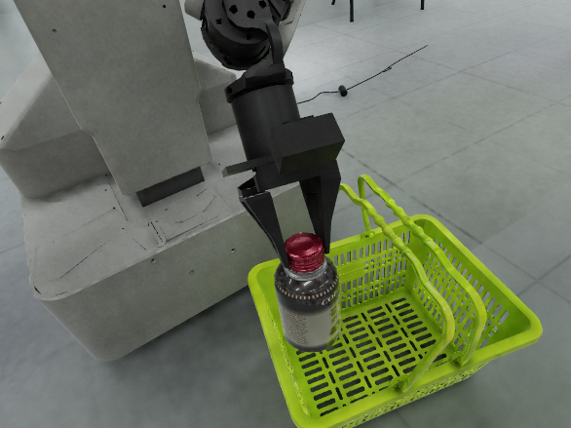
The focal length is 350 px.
What's the depth to the green basket at x=400, y=392?
Approx. 41.3 centimetres.
what depth is the point at x=522, y=320 at
Approx. 47.7 centimetres.
I'm trying to tell which is farther from the camera, the point at x=548, y=347 or the point at x=458, y=206.
The point at x=458, y=206.
For my depth test, please say which of the point at x=364, y=100 and the point at x=140, y=8 is the farther object.
The point at x=364, y=100.
Tell me how far into the scene the point at x=442, y=125 sits, measured from the camera.
Approx. 120.2 centimetres.
Could you work out the distance between the point at x=522, y=320 and the green basket at x=400, y=392?
Approx. 20.7 centimetres.
Estimate the camera's range to the point at x=203, y=228.
Approx. 55.8 centimetres.
